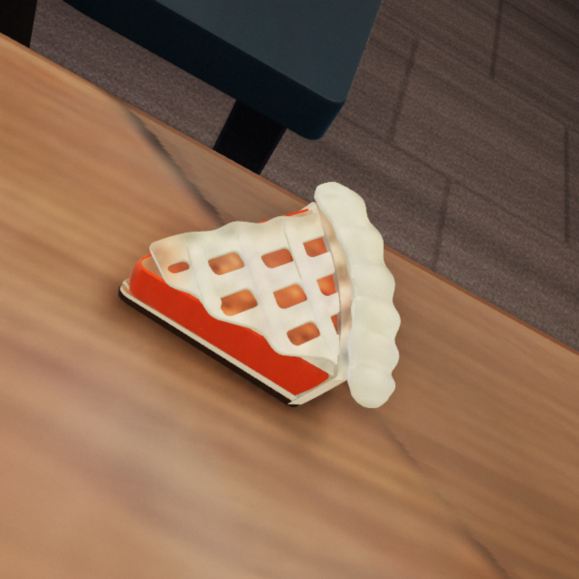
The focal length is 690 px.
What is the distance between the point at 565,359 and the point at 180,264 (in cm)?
14.3

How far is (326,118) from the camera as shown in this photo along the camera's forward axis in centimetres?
26.7

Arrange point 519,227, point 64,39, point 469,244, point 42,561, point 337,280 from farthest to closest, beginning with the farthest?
point 519,227
point 469,244
point 64,39
point 337,280
point 42,561

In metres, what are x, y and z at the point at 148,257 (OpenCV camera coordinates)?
(-0.033, -0.008, 0.165)

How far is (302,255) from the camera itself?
7.23 inches

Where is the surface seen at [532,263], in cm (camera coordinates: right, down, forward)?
(54.6, -5.8, 156.0)

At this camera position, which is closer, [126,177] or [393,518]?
[393,518]

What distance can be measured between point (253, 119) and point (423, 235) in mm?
1152

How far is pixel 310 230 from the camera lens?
0.628 feet

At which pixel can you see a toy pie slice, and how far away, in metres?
(298, 330), 0.172 metres

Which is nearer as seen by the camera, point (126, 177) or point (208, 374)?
point (208, 374)

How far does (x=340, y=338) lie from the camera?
0.17 m

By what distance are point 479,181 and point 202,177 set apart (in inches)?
60.20

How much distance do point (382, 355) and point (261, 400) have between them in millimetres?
33

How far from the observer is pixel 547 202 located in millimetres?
1723

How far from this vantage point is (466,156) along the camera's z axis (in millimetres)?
1678

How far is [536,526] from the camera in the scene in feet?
0.64

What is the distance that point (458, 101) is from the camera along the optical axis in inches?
70.84
